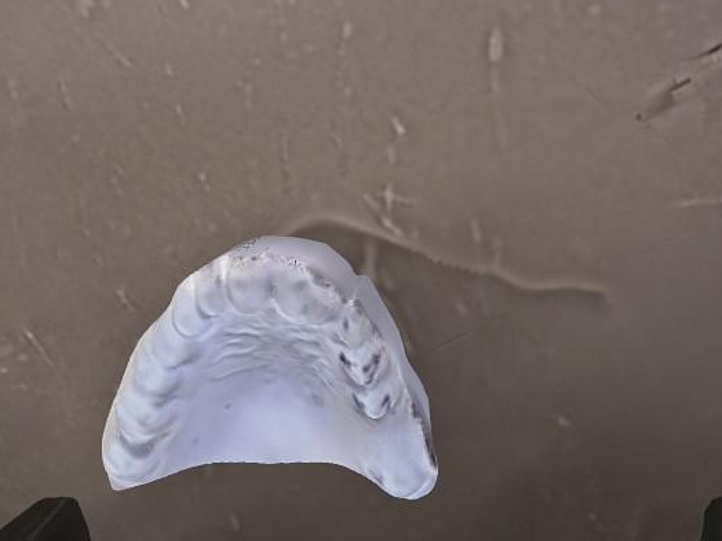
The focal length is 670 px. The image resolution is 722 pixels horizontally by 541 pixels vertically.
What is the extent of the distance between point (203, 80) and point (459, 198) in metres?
0.06

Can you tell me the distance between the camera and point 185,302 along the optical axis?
134mm

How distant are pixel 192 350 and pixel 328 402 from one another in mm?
32

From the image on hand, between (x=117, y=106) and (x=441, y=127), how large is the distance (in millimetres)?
73

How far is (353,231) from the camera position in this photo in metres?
0.15

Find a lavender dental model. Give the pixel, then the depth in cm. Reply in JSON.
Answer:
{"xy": [277, 350], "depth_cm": 14.8}

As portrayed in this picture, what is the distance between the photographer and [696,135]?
0.14m

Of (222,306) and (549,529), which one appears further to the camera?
(549,529)

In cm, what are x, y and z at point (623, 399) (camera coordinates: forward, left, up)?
(15.9, -6.3, -3.1)

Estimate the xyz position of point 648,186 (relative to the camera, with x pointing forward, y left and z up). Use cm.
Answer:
(14.8, -6.5, 1.9)

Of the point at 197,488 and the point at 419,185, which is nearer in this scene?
the point at 419,185

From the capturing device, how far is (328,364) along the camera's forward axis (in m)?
0.14

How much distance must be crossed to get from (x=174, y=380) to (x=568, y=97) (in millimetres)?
104

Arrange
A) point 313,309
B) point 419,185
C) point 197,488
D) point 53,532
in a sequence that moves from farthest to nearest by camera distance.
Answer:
point 197,488 > point 419,185 > point 313,309 > point 53,532

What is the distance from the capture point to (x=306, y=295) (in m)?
0.13

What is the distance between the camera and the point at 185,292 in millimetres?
136

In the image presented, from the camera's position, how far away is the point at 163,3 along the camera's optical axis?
147mm

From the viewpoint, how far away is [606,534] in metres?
0.17
